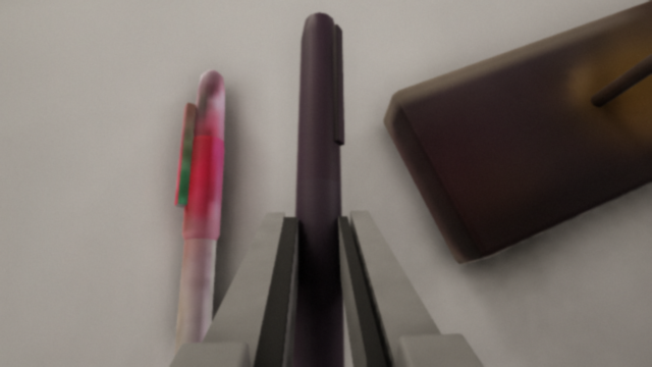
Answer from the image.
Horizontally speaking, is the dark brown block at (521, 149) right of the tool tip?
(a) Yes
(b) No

a

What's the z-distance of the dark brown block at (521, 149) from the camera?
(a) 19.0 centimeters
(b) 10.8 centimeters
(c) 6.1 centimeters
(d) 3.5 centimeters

b

